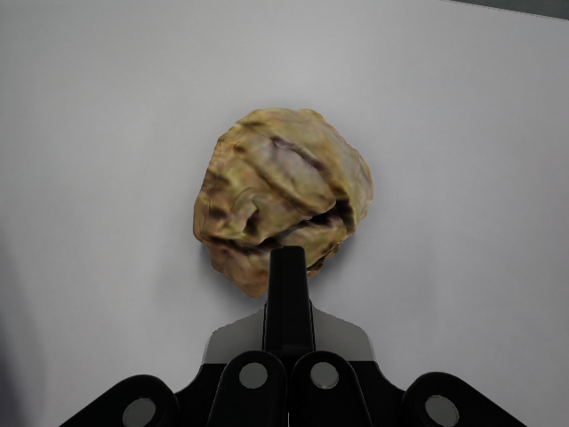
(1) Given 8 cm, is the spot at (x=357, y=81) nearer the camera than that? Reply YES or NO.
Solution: NO
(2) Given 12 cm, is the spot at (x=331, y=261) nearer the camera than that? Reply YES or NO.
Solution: NO
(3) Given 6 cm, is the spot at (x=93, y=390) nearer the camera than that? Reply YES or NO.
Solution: NO
